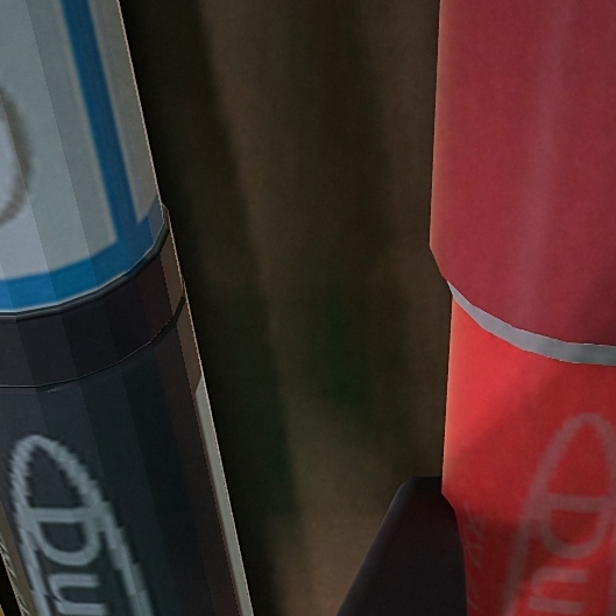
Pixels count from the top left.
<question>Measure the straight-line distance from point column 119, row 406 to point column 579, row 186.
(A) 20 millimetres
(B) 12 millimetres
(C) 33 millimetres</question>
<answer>C</answer>
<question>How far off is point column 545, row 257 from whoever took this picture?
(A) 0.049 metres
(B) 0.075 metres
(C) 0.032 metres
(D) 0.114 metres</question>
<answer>B</answer>
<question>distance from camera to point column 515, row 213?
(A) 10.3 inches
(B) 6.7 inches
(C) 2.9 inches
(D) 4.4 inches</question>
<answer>C</answer>
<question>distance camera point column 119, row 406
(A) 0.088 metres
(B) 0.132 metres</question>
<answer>A</answer>
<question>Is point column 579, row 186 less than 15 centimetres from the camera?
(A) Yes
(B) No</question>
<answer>A</answer>
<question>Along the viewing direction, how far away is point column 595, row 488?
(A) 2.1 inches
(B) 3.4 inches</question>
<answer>B</answer>
